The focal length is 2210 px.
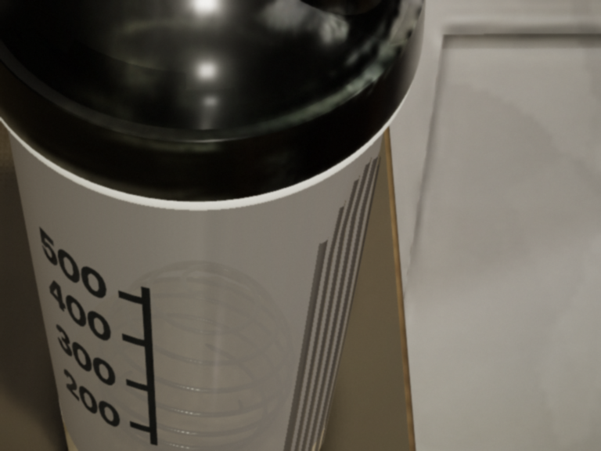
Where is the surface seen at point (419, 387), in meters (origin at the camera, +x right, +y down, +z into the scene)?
(0.057, 0.077, 1.056)

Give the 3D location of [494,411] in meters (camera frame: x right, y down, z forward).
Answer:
(0.095, 0.090, 1.077)

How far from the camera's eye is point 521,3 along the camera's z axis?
32.43 inches

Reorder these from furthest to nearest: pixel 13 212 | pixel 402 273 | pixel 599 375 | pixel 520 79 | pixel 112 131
pixel 599 375 → pixel 402 273 → pixel 520 79 → pixel 13 212 → pixel 112 131

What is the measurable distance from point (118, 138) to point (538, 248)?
55.6cm

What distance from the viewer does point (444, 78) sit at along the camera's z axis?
86.8 centimetres

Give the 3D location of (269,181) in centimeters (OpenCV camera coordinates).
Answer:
(-0.6, -0.9, 43.9)

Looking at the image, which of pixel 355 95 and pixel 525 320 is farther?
pixel 525 320

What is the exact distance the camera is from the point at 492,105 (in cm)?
88.3

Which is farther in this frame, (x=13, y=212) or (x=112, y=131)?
(x=13, y=212)

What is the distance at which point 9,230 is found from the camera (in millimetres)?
647

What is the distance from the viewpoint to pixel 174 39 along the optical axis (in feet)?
1.389

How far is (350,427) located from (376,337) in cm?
3.1

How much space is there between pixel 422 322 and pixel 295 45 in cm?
59.0

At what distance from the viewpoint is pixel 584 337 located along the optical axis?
1.025 m

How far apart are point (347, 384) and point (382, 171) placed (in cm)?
7.6

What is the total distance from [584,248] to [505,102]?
11.2 cm

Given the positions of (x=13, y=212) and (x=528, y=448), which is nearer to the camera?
(x=13, y=212)

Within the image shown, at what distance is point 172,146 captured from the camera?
0.426m

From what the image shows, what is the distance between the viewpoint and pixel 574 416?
108.4cm

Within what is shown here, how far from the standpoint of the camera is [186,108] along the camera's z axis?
1.395 feet

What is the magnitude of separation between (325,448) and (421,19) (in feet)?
0.621

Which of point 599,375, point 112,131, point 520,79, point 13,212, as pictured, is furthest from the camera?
point 599,375
